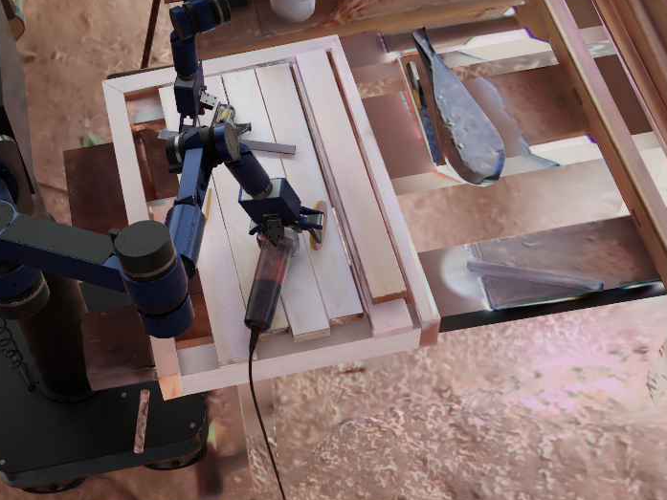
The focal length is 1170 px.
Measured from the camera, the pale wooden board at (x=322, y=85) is 2.57 m away.
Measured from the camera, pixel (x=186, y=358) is 2.26 m away.
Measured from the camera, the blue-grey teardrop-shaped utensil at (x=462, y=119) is 2.61 m away.
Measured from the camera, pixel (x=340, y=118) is 2.51 m away.
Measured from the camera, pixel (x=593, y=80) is 2.68 m away.
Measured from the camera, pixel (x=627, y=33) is 2.77 m away.
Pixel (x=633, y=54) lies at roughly 2.73 m from the camera.
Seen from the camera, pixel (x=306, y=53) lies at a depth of 2.62 m.
